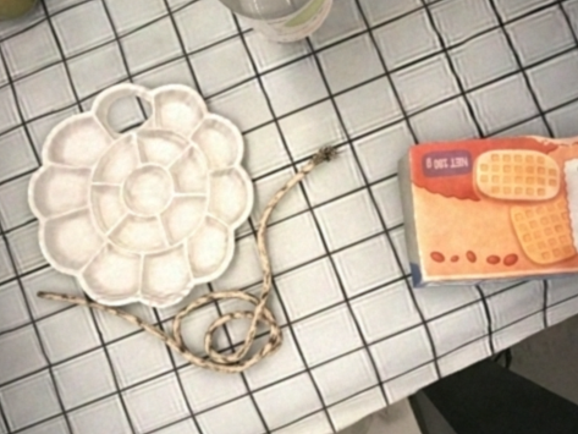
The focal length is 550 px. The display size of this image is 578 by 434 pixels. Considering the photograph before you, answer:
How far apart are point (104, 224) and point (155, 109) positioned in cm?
10.1

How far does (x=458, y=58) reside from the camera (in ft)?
1.430

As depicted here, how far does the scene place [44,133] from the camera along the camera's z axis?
1.490 ft

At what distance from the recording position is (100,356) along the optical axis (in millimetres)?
432

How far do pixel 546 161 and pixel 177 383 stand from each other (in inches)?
12.51

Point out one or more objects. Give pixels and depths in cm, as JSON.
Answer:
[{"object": "rope", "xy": [274, 201], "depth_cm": 42.7}, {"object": "white flower-shaped paint palette", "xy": [160, 241], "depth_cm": 43.7}]

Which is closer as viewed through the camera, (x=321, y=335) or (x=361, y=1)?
(x=321, y=335)

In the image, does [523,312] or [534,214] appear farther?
[523,312]

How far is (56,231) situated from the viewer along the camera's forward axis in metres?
0.444

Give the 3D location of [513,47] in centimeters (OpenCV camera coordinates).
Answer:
(17.6, -13.3, 43.3)

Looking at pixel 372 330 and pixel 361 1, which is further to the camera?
pixel 361 1

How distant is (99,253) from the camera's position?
0.430 meters

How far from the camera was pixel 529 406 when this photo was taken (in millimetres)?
675

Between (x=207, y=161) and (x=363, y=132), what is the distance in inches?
4.95

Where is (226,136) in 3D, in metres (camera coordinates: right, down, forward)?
(-0.050, -0.065, 0.442)

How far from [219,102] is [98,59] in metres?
0.109

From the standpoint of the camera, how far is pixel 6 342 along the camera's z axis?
1.440 ft

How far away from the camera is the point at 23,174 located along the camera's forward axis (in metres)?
0.453
